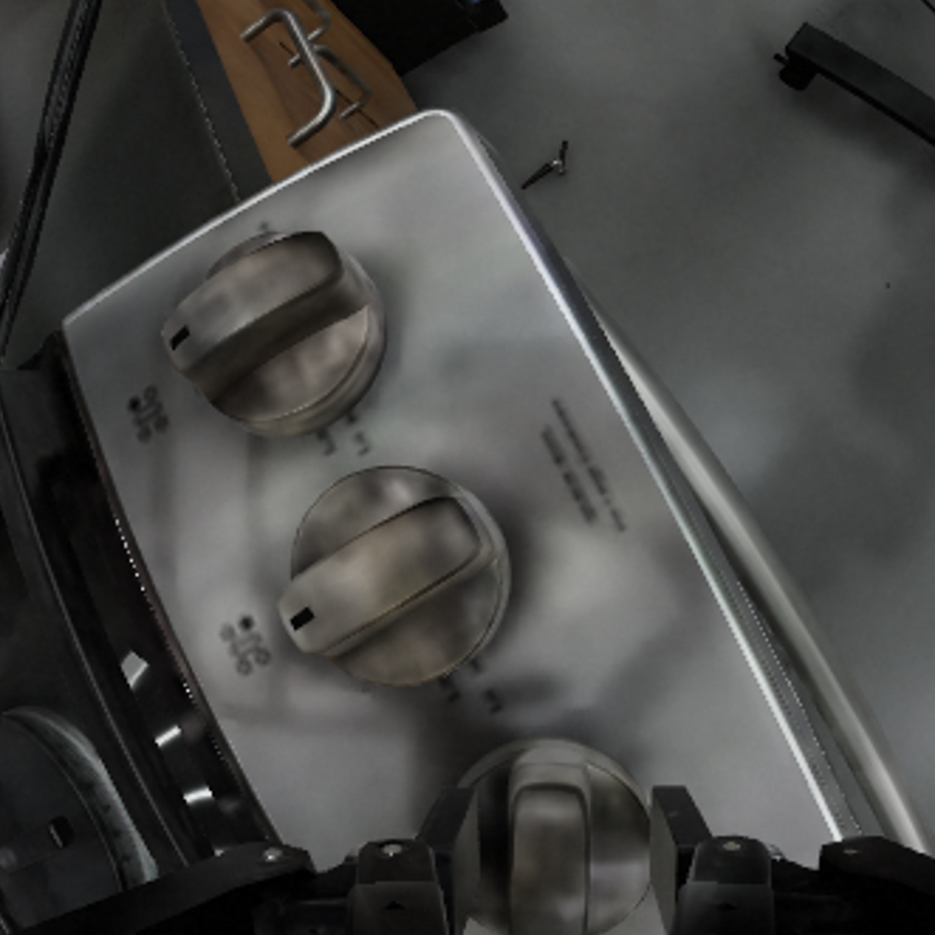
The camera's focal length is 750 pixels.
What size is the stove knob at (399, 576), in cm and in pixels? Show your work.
Real size ≈ 5.1 cm
Endpoints: (299, 526), (499, 626)
Size in pixels = sqrt((499 - 299)^2 + (626 - 526)^2) = 224 px
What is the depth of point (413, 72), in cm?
112.0
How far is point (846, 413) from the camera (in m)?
1.016
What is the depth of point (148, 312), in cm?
18.3
